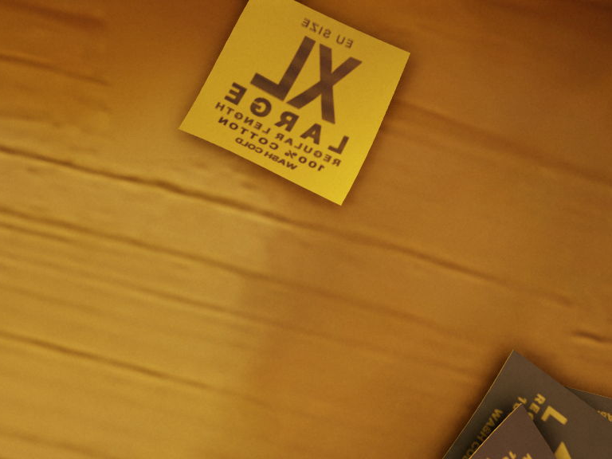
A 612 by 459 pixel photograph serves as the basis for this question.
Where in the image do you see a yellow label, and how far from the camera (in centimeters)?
(268, 86), 17.1 centimeters

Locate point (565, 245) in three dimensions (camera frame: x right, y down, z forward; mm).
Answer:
(57, 3, 168)

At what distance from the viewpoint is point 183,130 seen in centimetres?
16.8

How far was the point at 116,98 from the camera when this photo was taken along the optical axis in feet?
0.563

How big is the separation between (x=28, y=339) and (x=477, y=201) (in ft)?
0.323

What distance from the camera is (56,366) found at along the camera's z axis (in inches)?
6.31

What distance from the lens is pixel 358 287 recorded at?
16.5 centimetres

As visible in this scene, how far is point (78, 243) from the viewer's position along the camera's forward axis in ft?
0.542

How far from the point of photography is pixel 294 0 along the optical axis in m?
0.175

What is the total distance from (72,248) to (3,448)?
0.042m

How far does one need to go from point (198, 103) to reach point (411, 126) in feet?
0.153

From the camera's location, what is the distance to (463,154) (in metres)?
0.171

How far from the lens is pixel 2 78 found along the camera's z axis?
172 mm

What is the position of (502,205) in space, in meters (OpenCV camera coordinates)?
(0.043, -0.005, 0.169)

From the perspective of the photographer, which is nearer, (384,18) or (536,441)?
(536,441)
